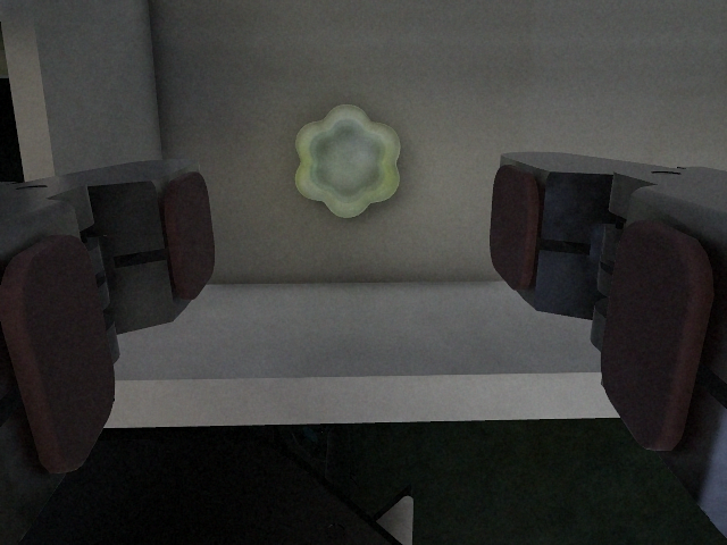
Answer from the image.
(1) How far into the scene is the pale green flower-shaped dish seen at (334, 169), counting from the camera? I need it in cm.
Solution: 24.5 cm.
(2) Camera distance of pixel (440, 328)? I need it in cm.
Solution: 19.7 cm.
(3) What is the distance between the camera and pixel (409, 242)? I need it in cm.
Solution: 26.9 cm.
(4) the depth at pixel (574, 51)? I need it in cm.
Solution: 25.1 cm.
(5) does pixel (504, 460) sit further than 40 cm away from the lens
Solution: Yes.
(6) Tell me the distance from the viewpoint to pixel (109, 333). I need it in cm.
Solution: 9.8 cm.
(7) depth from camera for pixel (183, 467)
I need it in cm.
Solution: 32.0 cm.
